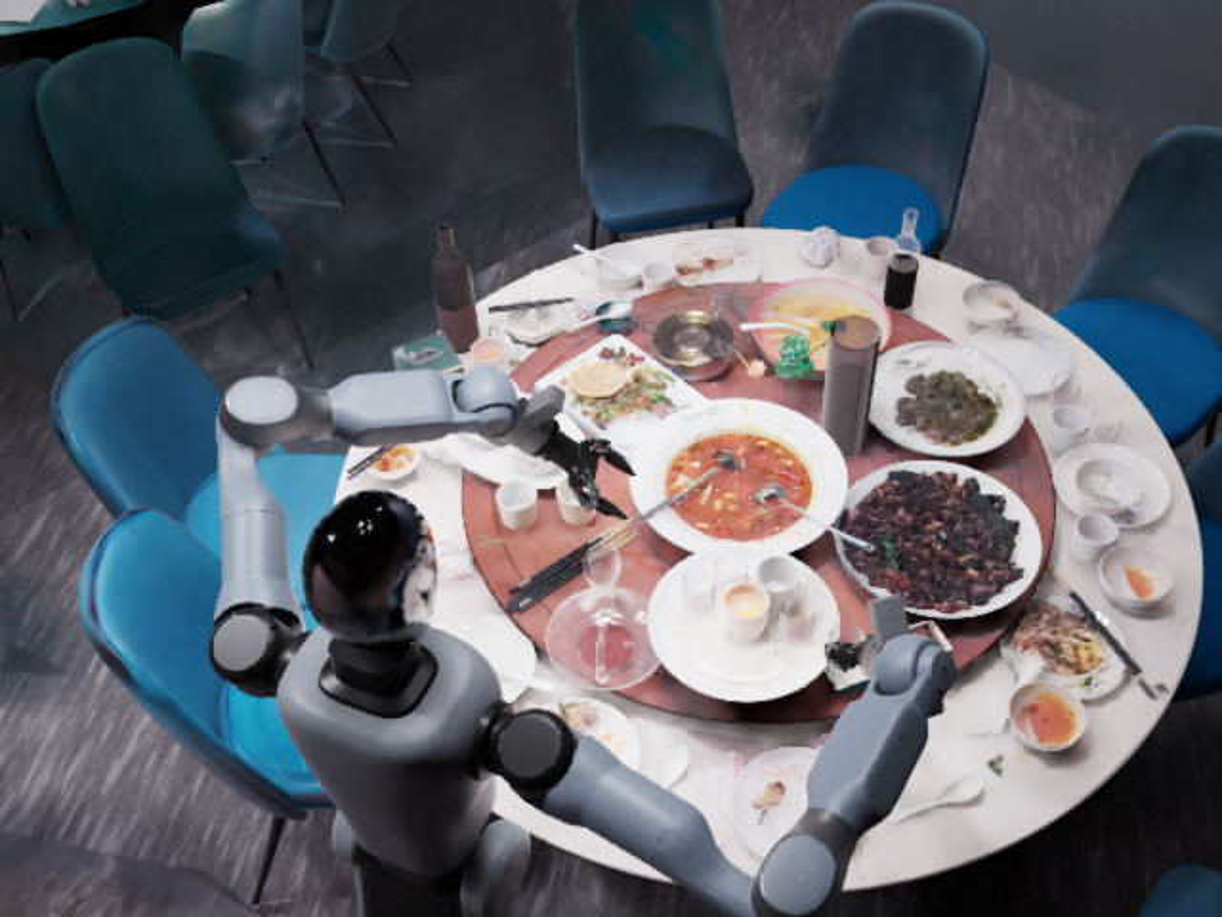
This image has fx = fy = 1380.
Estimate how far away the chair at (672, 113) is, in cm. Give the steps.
Actual span: about 44.4 cm
Endpoints: (578, 126), (732, 105)
Span in the image = sqrt((732 - 578)^2 + (126 - 105)^2) = 155 px
Distance = focal length * actual span / span in the image = 1380 * 44.4 / 155 = 395.3 cm
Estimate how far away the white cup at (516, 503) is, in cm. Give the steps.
Actual span: about 9.2 cm
Endpoints: (516, 479), (516, 530)
Span in the image = 530 - 479 = 51 px
Distance = focal length * actual span / span in the image = 1380 * 9.2 / 51 = 248.9 cm
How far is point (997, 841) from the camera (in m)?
2.094
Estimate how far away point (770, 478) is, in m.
2.482
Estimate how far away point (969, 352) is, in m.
2.686
